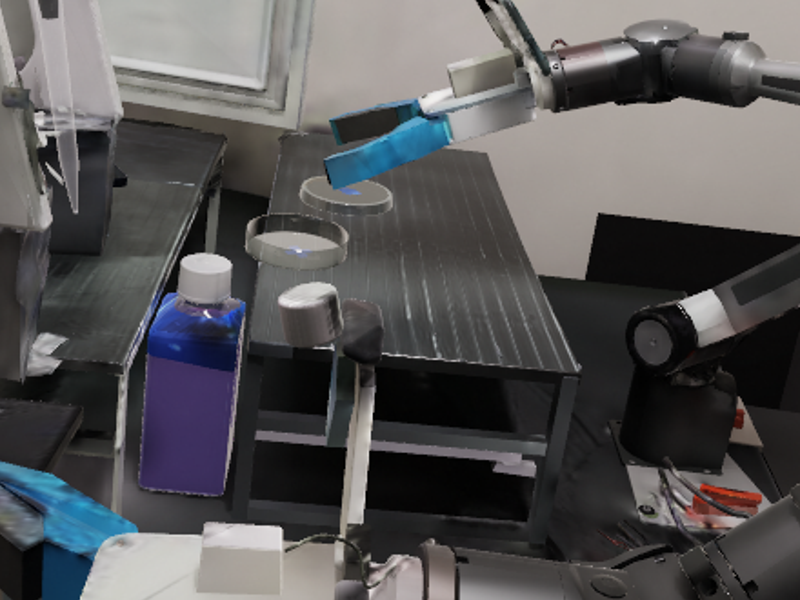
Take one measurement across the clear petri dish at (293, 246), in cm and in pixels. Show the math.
True size ≈ 8.8 cm
Opposite edges: (245, 237), (347, 247)
Size in the image = √((347 − 245)² + (247 − 237)²) = 102 px
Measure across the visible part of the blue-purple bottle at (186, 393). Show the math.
True size ≈ 6.9 cm
Opposite edges: (145, 389), (235, 398)
Size in the image = √((235 − 145)² + (398 − 389)²) = 90 px
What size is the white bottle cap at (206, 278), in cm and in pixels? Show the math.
True size ≈ 3.9 cm
Opposite edges: (178, 278), (230, 278)
Size in the image = 230 − 178 = 52 px
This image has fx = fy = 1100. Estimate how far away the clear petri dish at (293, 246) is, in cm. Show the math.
Distance from the camera = focal length × true size ÷ size in the image = 1100 × 8.8 ÷ 102 = 94.9 cm
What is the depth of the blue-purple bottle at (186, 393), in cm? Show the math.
Distance from the camera = focal length × true size ÷ size in the image = 1100 × 6.9 ÷ 90 = 84.3 cm
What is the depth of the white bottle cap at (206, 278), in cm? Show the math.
Distance from the camera = focal length × true size ÷ size in the image = 1100 × 3.9 ÷ 52 = 82.5 cm
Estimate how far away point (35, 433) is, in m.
0.598
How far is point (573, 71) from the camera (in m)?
0.964
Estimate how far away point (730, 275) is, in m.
1.438
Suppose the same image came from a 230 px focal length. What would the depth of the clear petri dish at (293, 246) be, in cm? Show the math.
Distance from the camera = focal length × true size ÷ size in the image = 230 × 8.8 ÷ 102 = 19.8 cm
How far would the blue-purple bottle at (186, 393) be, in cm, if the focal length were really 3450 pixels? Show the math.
Distance from the camera = focal length × true size ÷ size in the image = 3450 × 6.9 ÷ 90 = 264.5 cm
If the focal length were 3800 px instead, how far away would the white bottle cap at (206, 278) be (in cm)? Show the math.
Distance from the camera = focal length × true size ÷ size in the image = 3800 × 3.9 ÷ 52 = 285.0 cm
